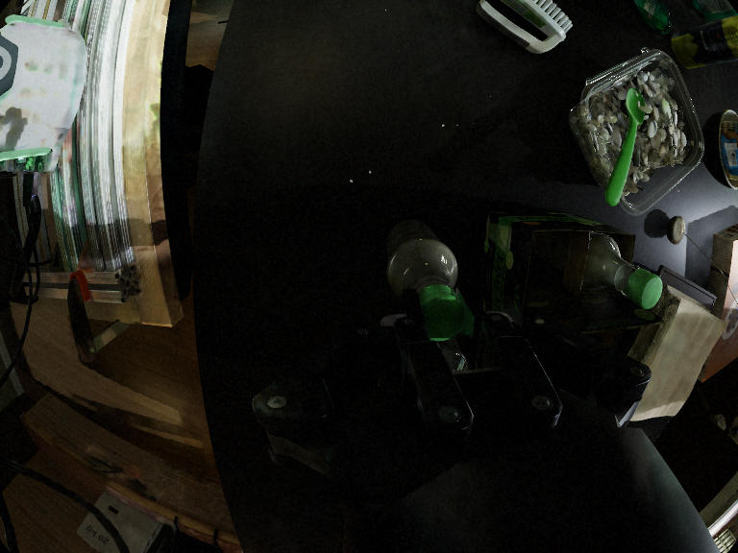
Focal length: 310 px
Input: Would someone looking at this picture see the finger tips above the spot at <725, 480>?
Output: Yes.
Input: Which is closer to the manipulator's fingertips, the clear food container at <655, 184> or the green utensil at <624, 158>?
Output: It's the green utensil that's closer.
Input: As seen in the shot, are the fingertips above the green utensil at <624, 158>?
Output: No.
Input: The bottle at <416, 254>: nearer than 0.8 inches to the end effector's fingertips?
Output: No
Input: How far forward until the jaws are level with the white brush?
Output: It's 5.1 inches.
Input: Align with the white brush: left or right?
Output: Looks like right.
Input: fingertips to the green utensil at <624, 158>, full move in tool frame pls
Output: Move 7.9 inches right, 4.1 inches up and 3.4 inches forward.
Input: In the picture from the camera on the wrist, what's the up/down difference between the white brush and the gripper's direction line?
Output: The white brush is 9.5 inches up.
